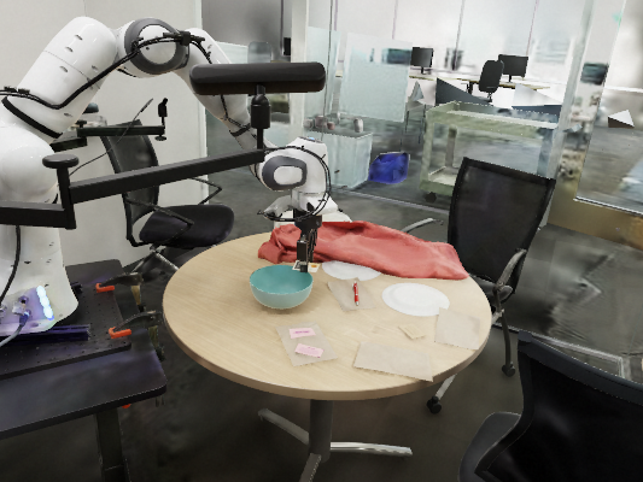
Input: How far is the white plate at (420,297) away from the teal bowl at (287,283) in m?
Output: 0.38
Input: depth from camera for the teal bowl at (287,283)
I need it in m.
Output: 1.44
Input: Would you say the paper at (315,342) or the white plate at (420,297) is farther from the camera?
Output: white plate
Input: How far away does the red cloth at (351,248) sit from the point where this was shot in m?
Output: 1.59
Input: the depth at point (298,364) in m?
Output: 1.12
